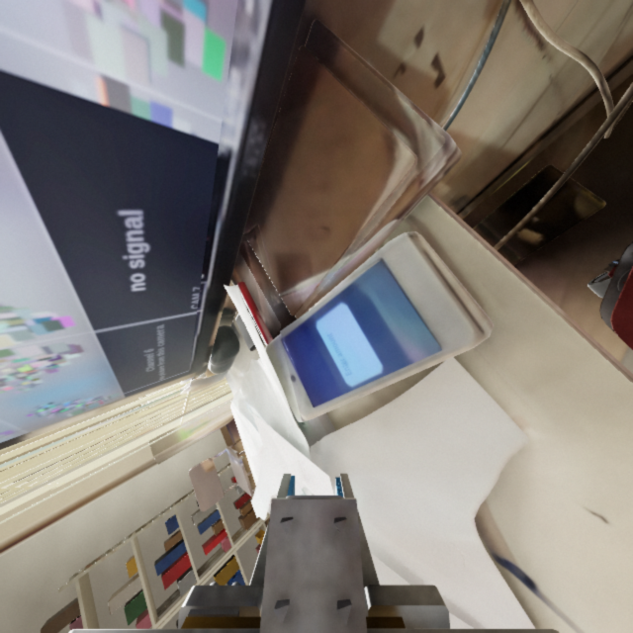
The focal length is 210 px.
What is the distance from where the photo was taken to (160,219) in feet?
0.477

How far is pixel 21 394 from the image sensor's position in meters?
0.200

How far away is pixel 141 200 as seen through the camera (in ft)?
0.430

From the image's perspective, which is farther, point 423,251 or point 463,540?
point 463,540

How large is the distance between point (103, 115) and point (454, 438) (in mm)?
277

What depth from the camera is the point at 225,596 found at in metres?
0.071

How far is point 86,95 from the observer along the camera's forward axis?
0.297 feet

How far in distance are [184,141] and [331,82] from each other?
101 mm

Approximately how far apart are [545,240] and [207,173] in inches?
31.97

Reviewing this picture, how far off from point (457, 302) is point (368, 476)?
0.624 ft

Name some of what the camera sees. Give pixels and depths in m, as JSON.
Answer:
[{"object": "white paper offcut", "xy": [277, 460], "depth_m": 0.311}]

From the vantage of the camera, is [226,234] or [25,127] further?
[226,234]

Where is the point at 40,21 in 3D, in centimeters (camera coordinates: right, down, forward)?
(-9.8, -10.5, 7.3)

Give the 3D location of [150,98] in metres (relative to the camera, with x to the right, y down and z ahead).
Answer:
(-0.081, -0.106, 0.101)

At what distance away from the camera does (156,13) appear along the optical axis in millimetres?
84

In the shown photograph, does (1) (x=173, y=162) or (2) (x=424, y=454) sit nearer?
(1) (x=173, y=162)

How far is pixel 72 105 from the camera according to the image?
0.297ft

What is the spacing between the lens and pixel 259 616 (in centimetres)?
6.8
